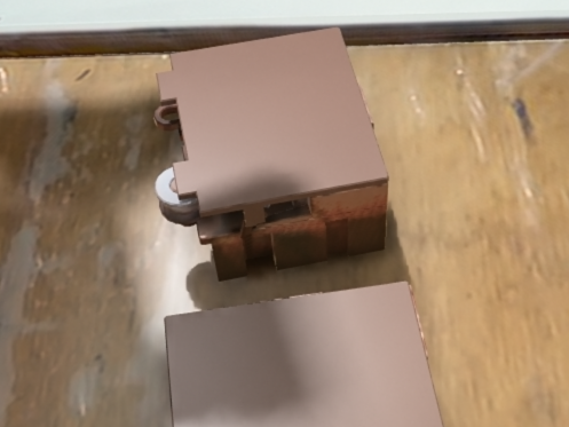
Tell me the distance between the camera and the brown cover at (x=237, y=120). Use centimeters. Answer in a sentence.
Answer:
The camera depth at the brown cover at (x=237, y=120) is 26.9 centimeters.
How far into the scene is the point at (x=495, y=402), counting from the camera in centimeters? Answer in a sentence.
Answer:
The camera sees the point at (x=495, y=402) at a depth of 24.9 centimeters.
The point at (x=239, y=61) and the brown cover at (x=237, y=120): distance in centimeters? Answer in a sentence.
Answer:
From the point at (x=239, y=61) to the brown cover at (x=237, y=120) it is 2.2 centimeters.
